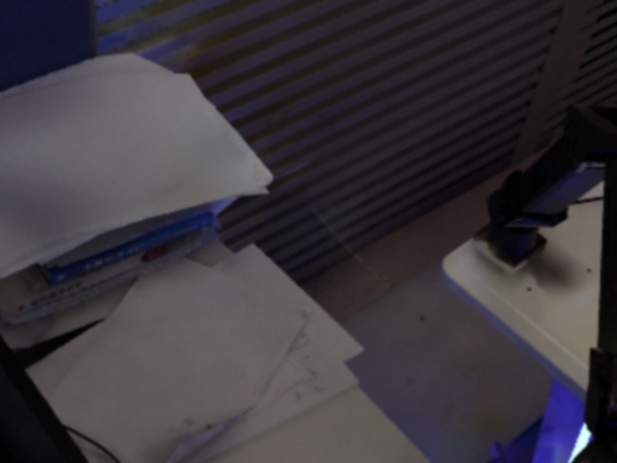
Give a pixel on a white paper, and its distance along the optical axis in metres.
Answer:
[158, 368], 1.303 metres

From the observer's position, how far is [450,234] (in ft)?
8.242

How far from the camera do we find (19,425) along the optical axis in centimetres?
74.9

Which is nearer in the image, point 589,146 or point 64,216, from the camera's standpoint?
point 589,146

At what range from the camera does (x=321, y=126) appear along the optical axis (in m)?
2.047

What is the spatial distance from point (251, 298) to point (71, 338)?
225 mm

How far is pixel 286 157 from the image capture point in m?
2.054

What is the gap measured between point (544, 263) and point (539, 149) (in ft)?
4.223

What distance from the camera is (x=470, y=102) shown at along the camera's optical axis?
7.751 ft

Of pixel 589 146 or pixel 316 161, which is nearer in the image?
pixel 589 146

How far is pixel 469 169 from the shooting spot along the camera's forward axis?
2.539 metres

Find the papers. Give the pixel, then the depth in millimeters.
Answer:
(19,203), 1289 millimeters

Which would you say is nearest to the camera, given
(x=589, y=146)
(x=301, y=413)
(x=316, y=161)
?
(x=589, y=146)

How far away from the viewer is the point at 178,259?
4.651ft

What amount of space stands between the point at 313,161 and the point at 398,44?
0.261m

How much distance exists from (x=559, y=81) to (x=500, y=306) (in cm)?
123.7

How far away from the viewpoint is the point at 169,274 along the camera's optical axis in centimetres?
139.9

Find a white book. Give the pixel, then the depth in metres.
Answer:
[7, 298], 1.285 metres

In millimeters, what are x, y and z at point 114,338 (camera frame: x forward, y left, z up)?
(1324, 229, -126)

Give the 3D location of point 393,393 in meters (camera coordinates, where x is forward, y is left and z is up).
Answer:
(2.215, -0.167, -0.318)
